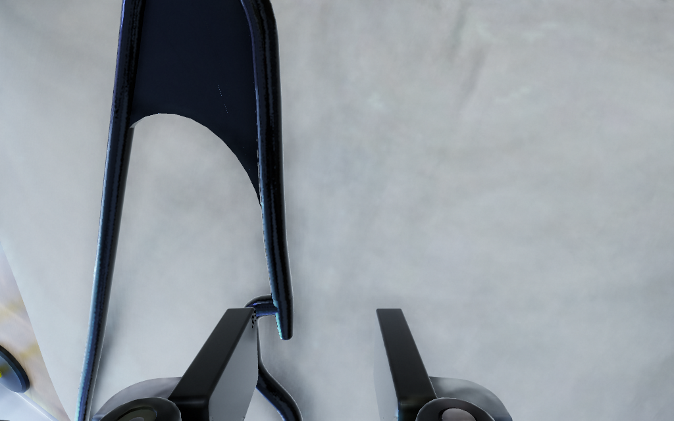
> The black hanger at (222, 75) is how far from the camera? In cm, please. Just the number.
9.3
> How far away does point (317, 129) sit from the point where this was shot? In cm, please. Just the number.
13.7
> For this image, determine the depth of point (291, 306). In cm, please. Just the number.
11.5
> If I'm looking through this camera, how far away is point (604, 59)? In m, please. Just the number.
0.134
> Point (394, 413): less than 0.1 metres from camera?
yes
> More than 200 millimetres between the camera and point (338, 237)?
no
